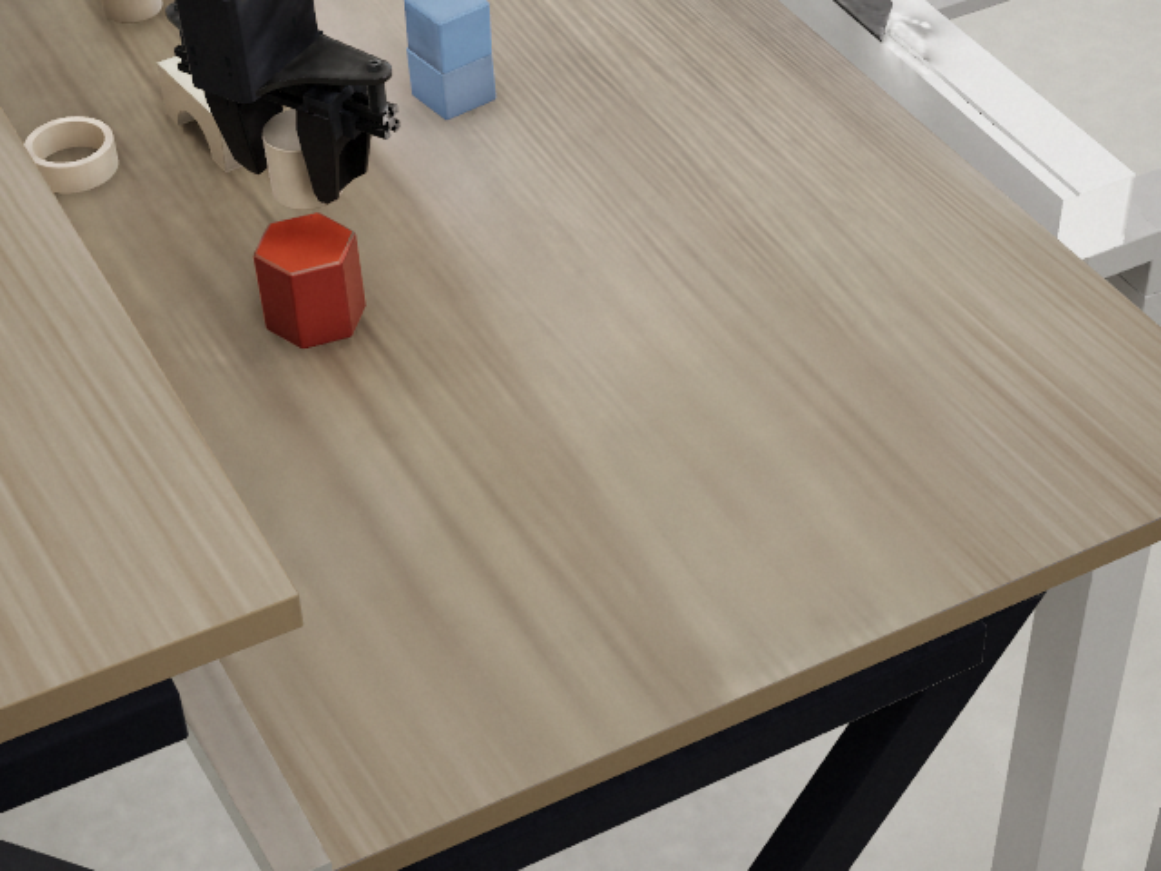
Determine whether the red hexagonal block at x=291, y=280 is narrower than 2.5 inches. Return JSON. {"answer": true}
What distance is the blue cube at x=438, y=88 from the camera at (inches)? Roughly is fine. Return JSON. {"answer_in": 40}
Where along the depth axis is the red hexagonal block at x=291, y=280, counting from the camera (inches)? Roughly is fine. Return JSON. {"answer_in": 35}
